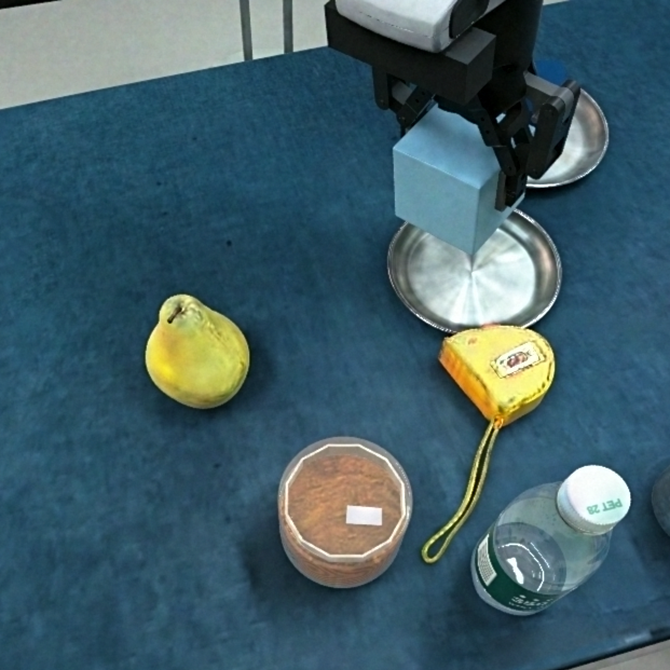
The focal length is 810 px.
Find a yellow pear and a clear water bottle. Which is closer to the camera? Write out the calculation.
Yellow pear: pixel (199, 347), depth ≈ 55.9 cm
Clear water bottle: pixel (530, 583), depth ≈ 46.2 cm
Compare the depths: 46.2 < 55.9
Closer: clear water bottle
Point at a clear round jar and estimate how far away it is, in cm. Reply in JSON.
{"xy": [353, 579], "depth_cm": 53.0}
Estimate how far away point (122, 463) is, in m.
0.593
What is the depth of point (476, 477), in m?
0.587
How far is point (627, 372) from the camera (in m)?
0.623
